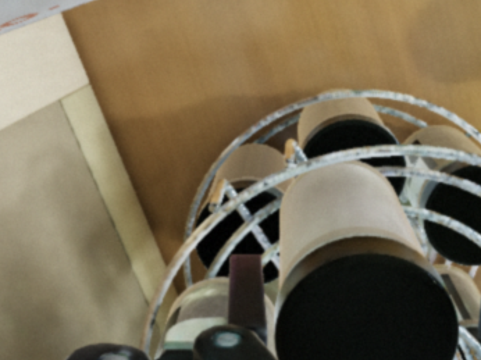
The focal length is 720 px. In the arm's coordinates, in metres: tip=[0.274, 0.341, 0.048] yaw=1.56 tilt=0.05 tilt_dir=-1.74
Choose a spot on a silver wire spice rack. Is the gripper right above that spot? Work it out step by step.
Silver wire spice rack: pixel (274, 249)
Spot straight below the gripper: (365, 272)
Error right in the picture ≈ -0.024 m
Error up in the picture ≈ -0.024 m (as if seen from straight overhead; perspective puts the point's pixel above the landing spot)
Picture right, in the arm's axes = (cos(yaw), sin(yaw)) = (cos(1.56), sin(1.56)) = (0.011, 1.000)
Picture up, in the arm's axes = (-sin(yaw), cos(yaw)) = (-1.000, 0.011)
Move = error right · picture right + error up · picture up = -0.024 · (0.011, 1.000) + (-0.024) · (-1.000, 0.011) = (0.024, -0.024) m
New position = tip + move = (0.274, 0.341) + (0.024, -0.024) = (0.298, 0.317) m
Distance to move = √(0.024² + (-0.024)²) = 0.034 m
Lined up (within 0.02 m)? 0.034 ≥ 0.02, so no
